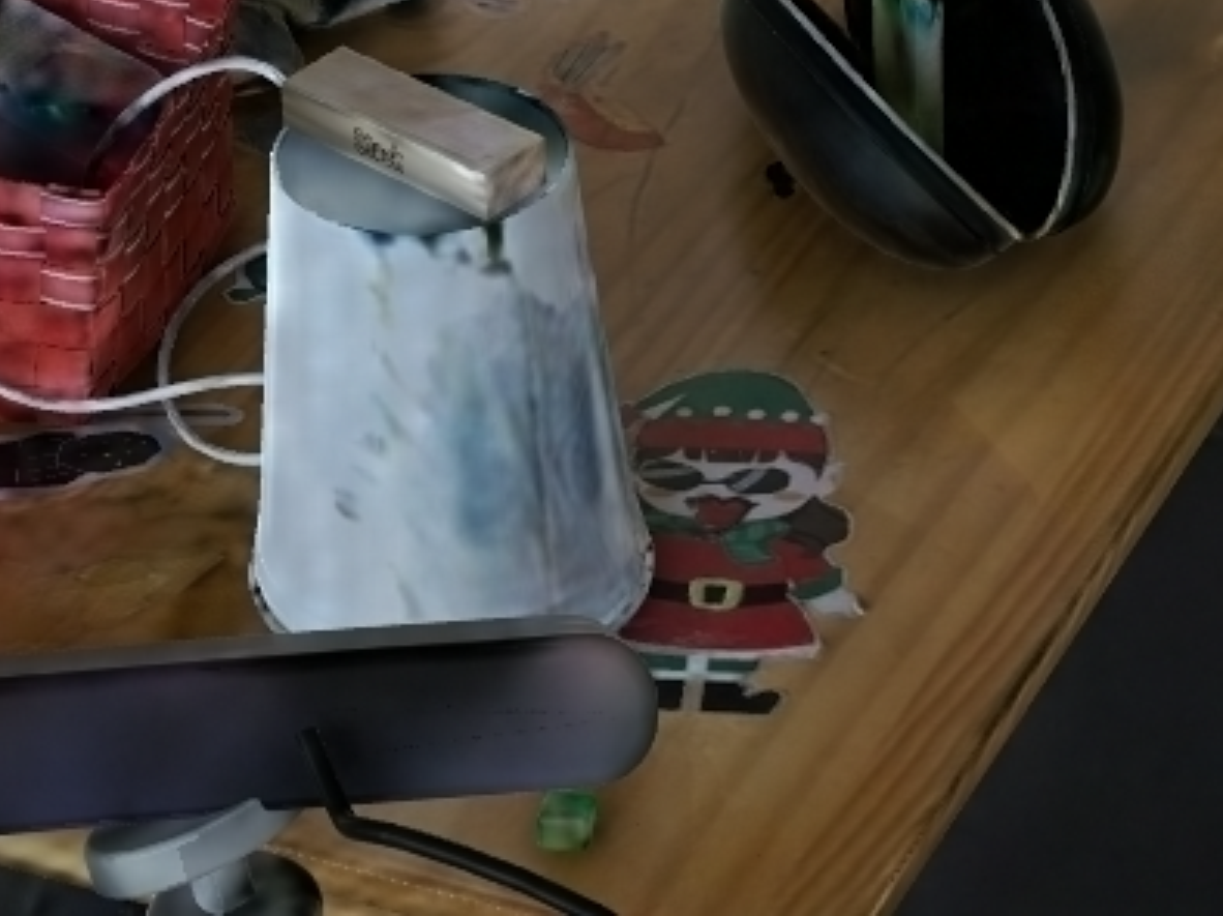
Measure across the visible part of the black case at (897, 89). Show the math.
True size ≈ 10.8 cm
Edges: (767, 142), (1094, 9)
Apparent size = √((1094 - 767)² + (142 - 9)²) = 353 px
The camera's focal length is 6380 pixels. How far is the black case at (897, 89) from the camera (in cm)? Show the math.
Depth = focal length × true size / apparent size = 6380 × 10.8 / 353 = 195.2 cm
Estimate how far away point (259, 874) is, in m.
1.226
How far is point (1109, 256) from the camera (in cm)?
194.4
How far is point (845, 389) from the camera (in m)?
1.884
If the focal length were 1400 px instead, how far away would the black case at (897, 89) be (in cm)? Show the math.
Depth = focal length × true size / apparent size = 1400 × 10.8 / 353 = 42.8 cm
